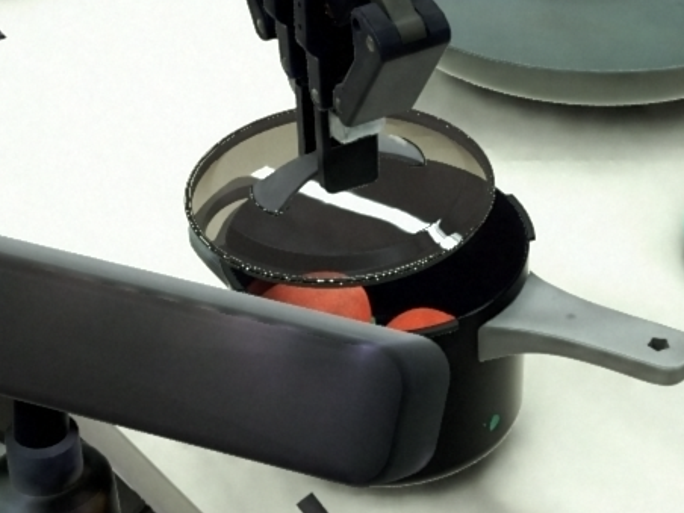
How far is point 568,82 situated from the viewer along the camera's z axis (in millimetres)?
1208

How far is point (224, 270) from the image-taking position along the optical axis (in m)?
1.024

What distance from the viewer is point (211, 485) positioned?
105.2 cm

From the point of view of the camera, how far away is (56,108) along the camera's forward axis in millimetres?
1261

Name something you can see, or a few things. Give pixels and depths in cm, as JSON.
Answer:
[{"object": "cookware", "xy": [282, 209], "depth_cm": 98.6}]

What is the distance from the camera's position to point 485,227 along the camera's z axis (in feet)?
3.529

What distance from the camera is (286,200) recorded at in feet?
3.235

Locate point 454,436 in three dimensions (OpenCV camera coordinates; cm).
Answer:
(4.2, 6.7, 103.1)

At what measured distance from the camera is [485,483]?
104.7 cm

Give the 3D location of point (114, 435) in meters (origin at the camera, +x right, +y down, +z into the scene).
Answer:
(-0.089, 0.069, 1.085)

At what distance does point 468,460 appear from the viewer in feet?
3.422
